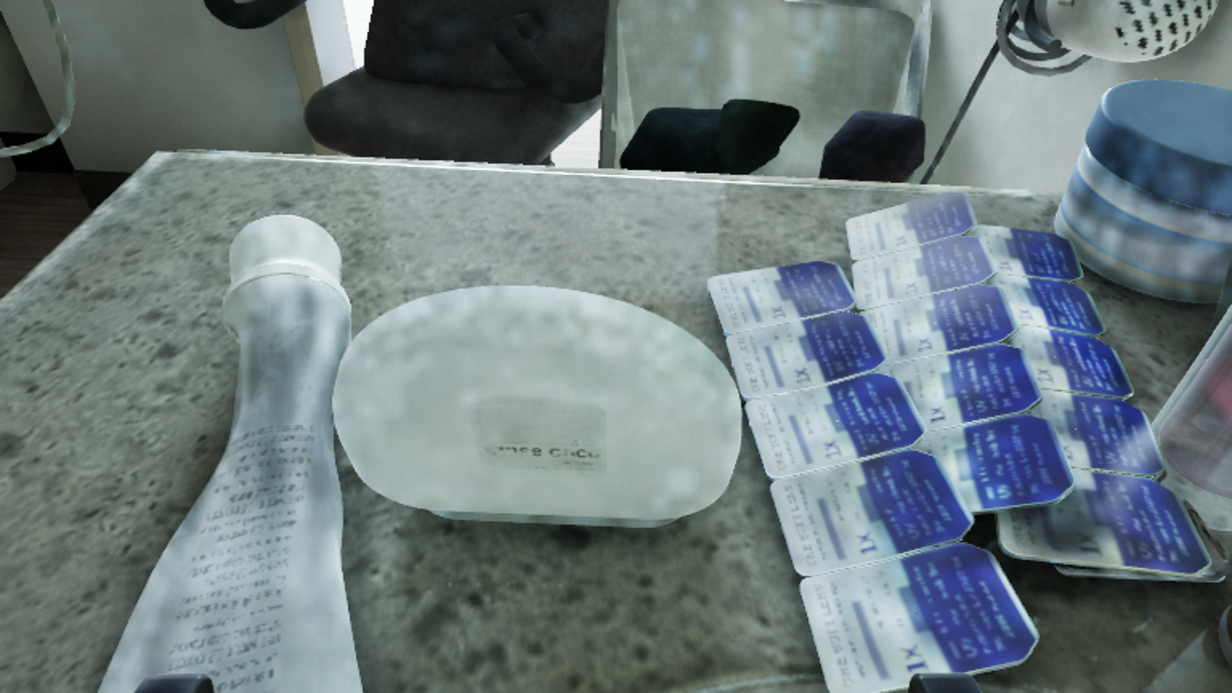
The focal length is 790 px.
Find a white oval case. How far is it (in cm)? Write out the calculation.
Location: (483, 437)
Opposite edges: (333, 395), (740, 413)
Size in the image = √((740 - 333)² + (413 - 395)²) = 407 px
True size ≈ 7.4 cm
Distance from the camera = focal length × true size / size in the image = 790 × 7.4 / 407 = 14.4 cm
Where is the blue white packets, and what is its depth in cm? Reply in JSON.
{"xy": [931, 608], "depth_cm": 17.3}
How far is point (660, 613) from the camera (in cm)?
18.1
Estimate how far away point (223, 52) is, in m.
1.56
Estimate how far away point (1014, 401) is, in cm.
21.2
